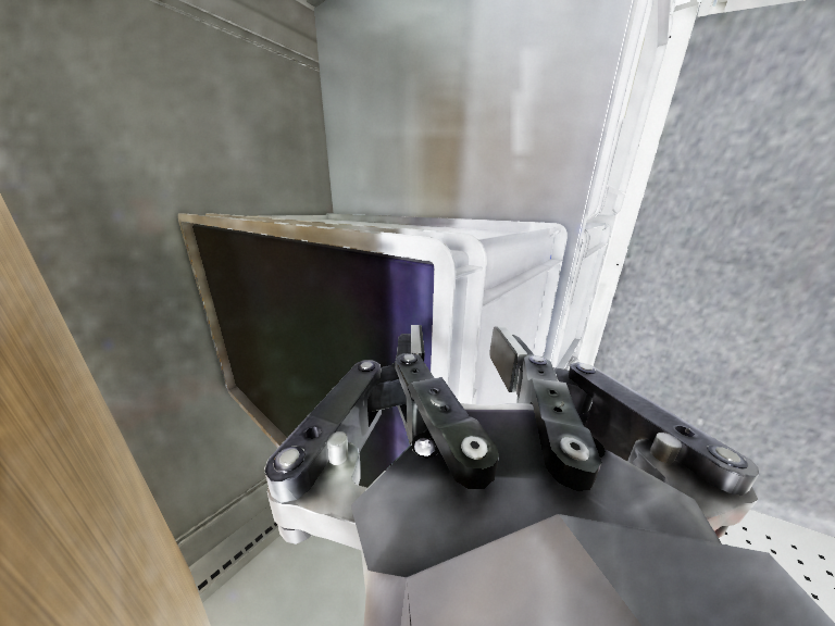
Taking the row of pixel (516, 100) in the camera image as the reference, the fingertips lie below it.
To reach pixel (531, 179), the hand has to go right.
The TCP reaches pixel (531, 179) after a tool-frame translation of 6.1 inches to the right, 4.5 inches up and 11.5 inches forward.
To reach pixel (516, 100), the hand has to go right.
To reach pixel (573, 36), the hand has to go right.
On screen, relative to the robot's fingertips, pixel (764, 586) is lower.
